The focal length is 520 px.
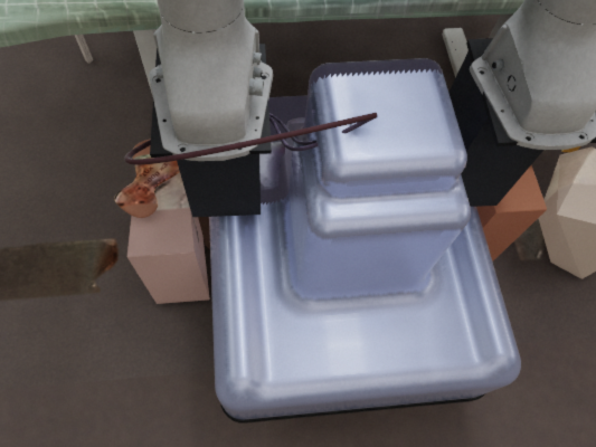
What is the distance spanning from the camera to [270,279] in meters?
1.027

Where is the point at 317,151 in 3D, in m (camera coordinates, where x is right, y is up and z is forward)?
(0.028, 0.106, 0.761)

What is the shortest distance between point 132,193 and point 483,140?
2.359 ft

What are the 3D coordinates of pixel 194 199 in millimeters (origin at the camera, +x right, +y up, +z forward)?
(-200, 46, 988)

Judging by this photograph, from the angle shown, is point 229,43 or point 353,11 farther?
point 353,11

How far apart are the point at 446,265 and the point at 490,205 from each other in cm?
16.7

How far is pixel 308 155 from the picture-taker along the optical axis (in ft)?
2.619

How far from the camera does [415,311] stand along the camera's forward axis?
1015mm

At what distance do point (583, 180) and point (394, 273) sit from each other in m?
0.610

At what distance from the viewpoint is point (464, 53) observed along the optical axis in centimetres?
179.5

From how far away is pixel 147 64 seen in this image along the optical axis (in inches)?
54.43

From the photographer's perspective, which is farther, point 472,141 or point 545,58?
point 472,141

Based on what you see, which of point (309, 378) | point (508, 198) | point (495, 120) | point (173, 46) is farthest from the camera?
point (508, 198)

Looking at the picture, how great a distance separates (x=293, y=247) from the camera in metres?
1.026

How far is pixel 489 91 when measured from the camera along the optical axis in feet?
2.609

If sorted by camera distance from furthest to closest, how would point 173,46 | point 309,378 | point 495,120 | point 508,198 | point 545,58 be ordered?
1. point 508,198
2. point 309,378
3. point 495,120
4. point 545,58
5. point 173,46

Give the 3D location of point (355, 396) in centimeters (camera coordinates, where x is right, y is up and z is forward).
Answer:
(10.6, -32.0, 96.1)

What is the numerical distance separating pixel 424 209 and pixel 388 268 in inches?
6.95

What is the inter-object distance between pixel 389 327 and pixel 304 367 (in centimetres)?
18.1

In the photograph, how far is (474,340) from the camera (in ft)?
3.262

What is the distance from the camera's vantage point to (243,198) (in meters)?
0.999

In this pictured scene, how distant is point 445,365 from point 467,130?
1.423ft

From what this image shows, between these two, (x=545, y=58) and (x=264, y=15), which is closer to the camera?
(x=545, y=58)
